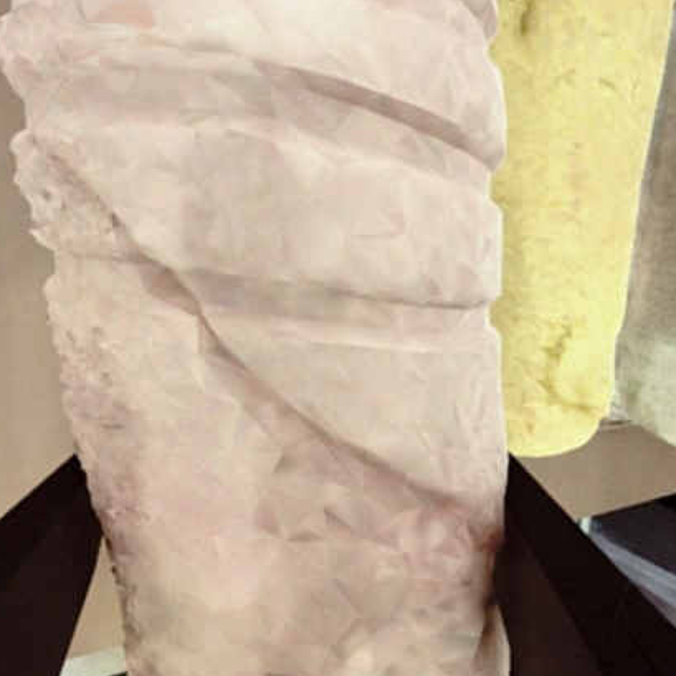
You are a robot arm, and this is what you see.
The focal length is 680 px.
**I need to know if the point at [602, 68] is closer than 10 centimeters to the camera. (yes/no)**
No.

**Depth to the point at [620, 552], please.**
173.5 centimeters.

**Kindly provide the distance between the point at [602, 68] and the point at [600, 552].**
17.0 centimeters.

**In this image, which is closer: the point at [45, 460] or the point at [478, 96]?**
The point at [478, 96].

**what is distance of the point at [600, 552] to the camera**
9.6 centimeters.

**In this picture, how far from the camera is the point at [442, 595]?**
10.0 centimeters.

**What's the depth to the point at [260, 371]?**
8.7 centimeters.

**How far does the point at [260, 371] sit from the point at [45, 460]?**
18.0 centimeters.

